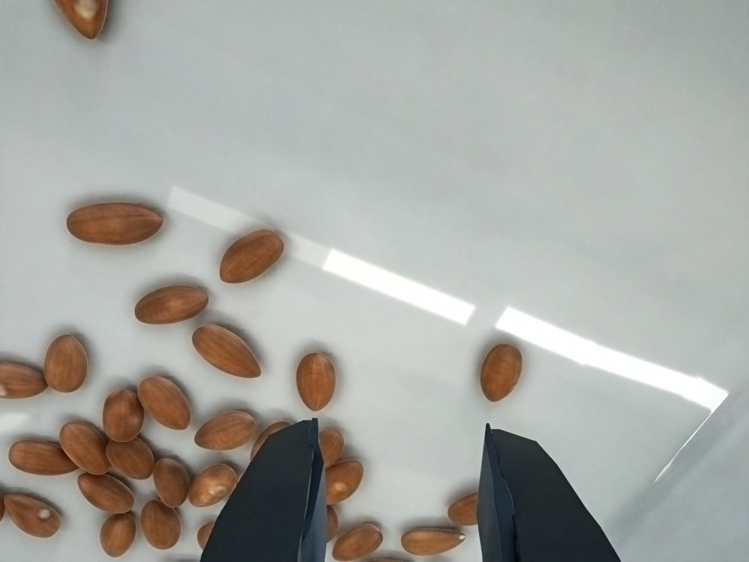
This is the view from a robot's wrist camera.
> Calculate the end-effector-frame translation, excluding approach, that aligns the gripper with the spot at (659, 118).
2.4 inches to the right, 2.5 inches up.
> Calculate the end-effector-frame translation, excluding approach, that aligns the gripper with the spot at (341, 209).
0.6 inches to the left, 1.6 inches up.
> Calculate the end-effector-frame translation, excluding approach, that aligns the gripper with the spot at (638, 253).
2.5 inches to the right, 1.1 inches up.
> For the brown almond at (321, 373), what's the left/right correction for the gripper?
0.8 inches to the left.
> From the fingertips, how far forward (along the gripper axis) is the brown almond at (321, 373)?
1.6 inches.
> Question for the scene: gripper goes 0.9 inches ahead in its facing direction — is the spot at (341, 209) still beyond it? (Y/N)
Y.
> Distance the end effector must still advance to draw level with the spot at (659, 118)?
1.9 inches.
